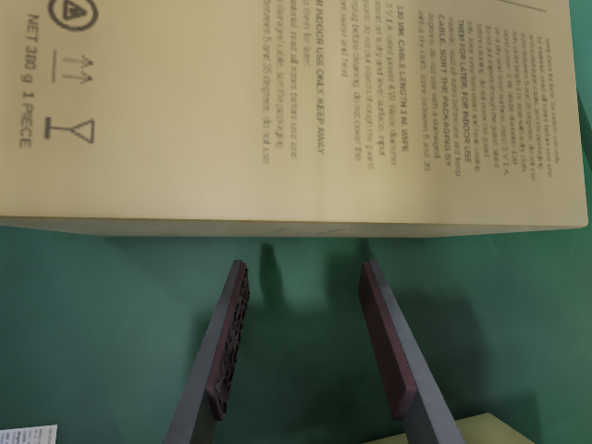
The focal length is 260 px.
pixel [186, 211] or pixel [104, 321] farther away: Pixel [104, 321]
pixel [388, 210] or pixel [181, 376] farther away: Pixel [181, 376]
range to pixel [218, 73]: 0.075 meters
